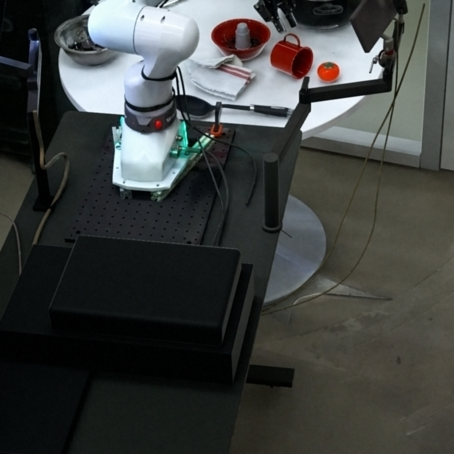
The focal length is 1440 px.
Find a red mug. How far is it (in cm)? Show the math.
Location: (297, 60)
Edges: (274, 45), (311, 65)
Size in pixels = √((311 - 274)² + (65 - 45)²) = 42 px
Physical size ≈ 11.6 cm
Depth = focal length × physical size / size in pixels = 1440 × 11.6 / 42 = 397.7 cm
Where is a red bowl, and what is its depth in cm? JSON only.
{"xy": [256, 29], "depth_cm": 400.9}
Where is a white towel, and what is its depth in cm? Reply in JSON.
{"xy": [207, 74], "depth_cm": 385.1}
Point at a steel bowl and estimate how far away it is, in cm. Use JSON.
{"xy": [68, 42], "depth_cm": 400.5}
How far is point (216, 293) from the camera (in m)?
2.85
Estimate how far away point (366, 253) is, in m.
4.42
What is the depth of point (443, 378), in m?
4.00
